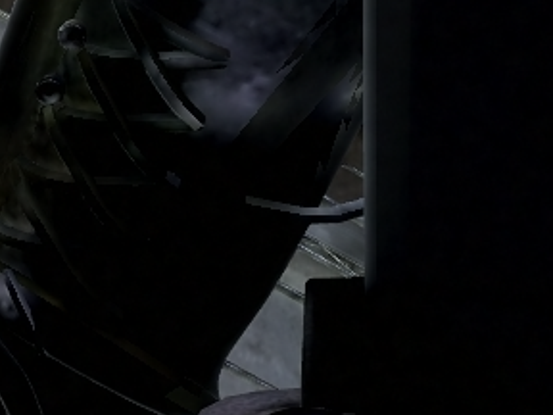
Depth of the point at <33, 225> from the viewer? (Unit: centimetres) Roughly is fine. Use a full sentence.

The point at <33, 225> lies at roughly 26 centimetres from the camera.

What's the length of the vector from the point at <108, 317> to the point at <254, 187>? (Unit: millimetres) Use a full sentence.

The distance of the point at <108, 317> from the point at <254, 187> is about 43 millimetres.

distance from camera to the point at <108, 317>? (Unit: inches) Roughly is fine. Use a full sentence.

The point at <108, 317> lies at roughly 10 inches from the camera.

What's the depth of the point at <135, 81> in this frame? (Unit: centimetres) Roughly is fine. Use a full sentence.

The distance between the lens and the point at <135, 81> is 26 centimetres.

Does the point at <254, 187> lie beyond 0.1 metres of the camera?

yes

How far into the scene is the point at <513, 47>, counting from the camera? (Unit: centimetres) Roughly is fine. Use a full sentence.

The point at <513, 47> is at a depth of 14 centimetres.

